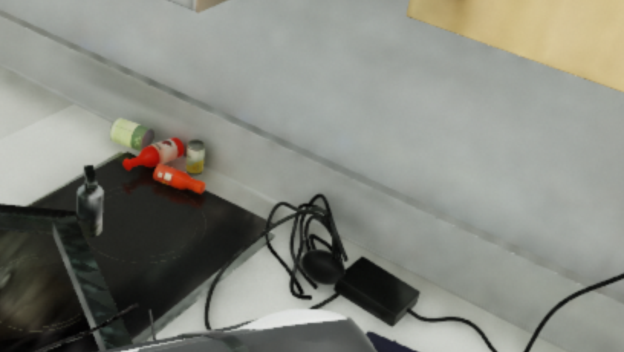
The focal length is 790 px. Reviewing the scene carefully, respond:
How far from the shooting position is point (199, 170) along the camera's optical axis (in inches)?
48.58

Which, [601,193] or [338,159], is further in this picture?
[338,159]

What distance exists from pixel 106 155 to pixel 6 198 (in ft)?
0.595

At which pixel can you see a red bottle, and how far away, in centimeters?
(175,150), 123.9 centimeters

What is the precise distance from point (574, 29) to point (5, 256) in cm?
78.3

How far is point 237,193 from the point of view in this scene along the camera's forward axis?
121.3 centimetres

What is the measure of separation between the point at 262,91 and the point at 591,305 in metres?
0.528

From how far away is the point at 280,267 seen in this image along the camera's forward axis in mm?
1087

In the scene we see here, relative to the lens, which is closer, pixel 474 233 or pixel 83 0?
pixel 474 233

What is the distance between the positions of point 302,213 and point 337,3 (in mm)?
283

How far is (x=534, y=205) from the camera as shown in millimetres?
997

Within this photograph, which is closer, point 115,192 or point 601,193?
point 601,193

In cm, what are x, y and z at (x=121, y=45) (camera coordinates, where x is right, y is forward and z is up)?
(-31.0, 126.9, 21.3)

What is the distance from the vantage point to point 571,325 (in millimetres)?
1021

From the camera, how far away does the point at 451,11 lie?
56.0cm

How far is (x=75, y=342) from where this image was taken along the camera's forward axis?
91.5 centimetres

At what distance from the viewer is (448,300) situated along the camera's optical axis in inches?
42.56

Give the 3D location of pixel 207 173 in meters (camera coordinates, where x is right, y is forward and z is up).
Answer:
(-0.167, 1.246, 0.004)

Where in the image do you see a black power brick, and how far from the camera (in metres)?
[387,306], 1.018 metres
